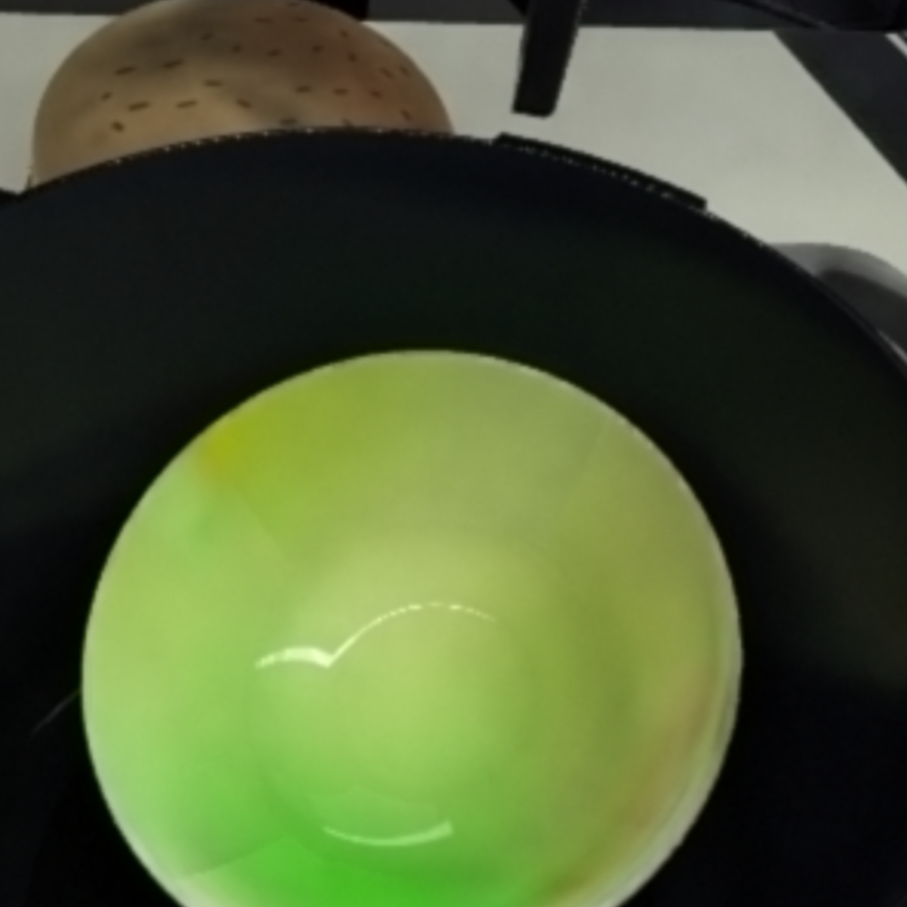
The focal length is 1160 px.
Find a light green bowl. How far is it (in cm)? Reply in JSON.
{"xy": [404, 551], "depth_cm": 18.3}
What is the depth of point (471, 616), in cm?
18.2
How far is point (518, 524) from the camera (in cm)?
18.1
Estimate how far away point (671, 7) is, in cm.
47.8
